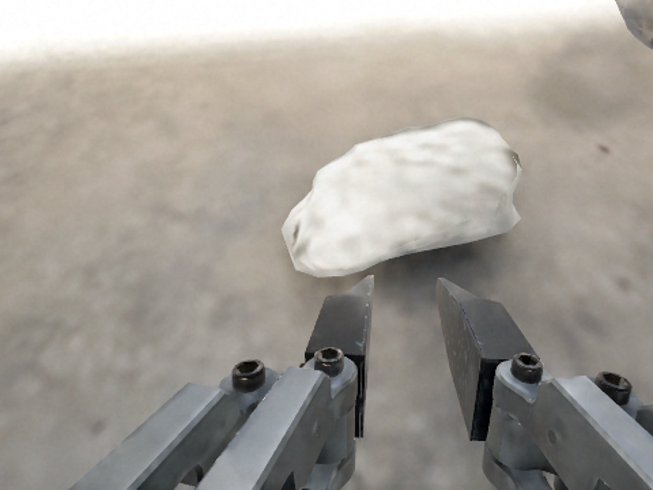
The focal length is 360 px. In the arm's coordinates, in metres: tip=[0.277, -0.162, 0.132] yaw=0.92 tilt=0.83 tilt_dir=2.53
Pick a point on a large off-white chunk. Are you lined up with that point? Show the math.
Large off-white chunk: pixel (471, 195)
Where the gripper would land if lowered vertically: (398, 350)
Gap right in the image ≈ 0.040 m
Gap up in the image ≈ 0.077 m
Image right, in the arm's axes = (cos(yaw), sin(yaw)) = (cos(0.92), sin(0.92)) = (0.606, 0.796)
Image up, in the arm's axes = (-sin(yaw), cos(yaw)) = (-0.796, 0.606)
Move = gap right × image right + gap up × image up = 0.040 × (0.606, 0.796) + 0.077 × (-0.796, 0.606) = (-0.037, 0.079) m
Goal = tip + move = (0.277, -0.162) + (-0.037, 0.079) = (0.240, -0.083) m
Distance to move = √((-0.037)² + 0.079²) = 0.087 m
Lined up (within 0.02 m)? 0.087 ≥ 0.02, so no
